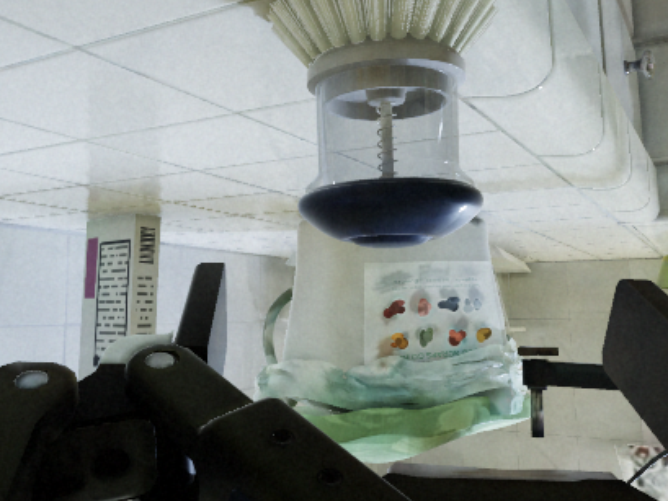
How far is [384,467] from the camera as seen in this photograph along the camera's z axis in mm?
1680

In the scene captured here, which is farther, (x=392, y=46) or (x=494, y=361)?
(x=494, y=361)

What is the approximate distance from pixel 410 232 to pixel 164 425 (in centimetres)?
13.1

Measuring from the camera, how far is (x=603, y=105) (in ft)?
1.614

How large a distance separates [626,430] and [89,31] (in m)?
1.432

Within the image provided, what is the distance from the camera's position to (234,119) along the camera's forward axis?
38.6 centimetres

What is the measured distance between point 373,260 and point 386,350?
0.084m

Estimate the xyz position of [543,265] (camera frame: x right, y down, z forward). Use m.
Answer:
(0.419, 0.026, 1.558)

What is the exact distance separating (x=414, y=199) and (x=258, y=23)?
0.093m

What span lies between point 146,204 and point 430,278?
11.33 inches

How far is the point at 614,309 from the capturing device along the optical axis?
16.4 centimetres

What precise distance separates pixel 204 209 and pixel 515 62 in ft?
1.523

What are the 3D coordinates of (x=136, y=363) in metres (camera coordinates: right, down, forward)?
(-0.031, 0.017, 0.113)

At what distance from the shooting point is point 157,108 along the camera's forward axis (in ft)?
1.179

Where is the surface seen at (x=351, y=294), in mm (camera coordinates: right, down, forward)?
(15, 40, 700)

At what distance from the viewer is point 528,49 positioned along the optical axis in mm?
309

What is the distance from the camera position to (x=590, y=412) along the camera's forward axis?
4.934 feet

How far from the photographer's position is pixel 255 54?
28.8 centimetres

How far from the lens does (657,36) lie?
90.5 centimetres
